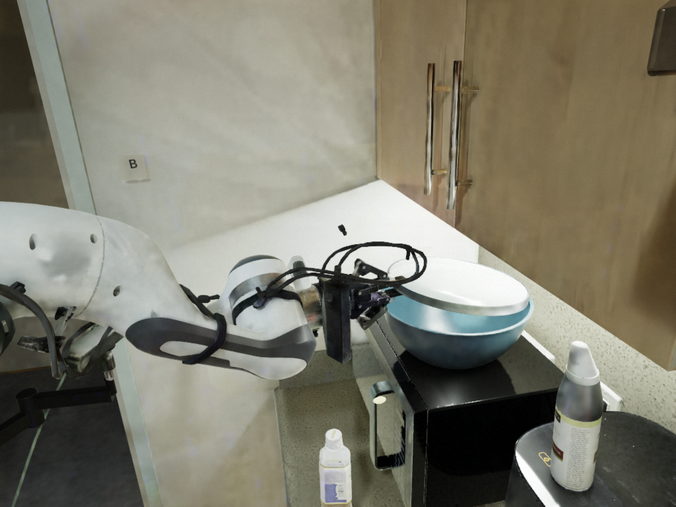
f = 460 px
Input: how far the small bottle near (330, 472) from the round lid near (441, 283)
[1] 81 centimetres
[2] 40 centimetres
[3] 9 centimetres
[4] 19 centimetres
Output: 2
Input: From the camera, how far is the round lid near (441, 283)?
[1] 85 centimetres
[2] 143 centimetres
Output: 1
Input: the depth at the small bottle near (330, 472)?
[1] 53 centimetres
[2] 83 centimetres
Output: 2
Input: Compute the depth of the spot at pixel (190, 135) in camera coordinates.
[1] 195 centimetres
[2] 104 centimetres
Output: 2
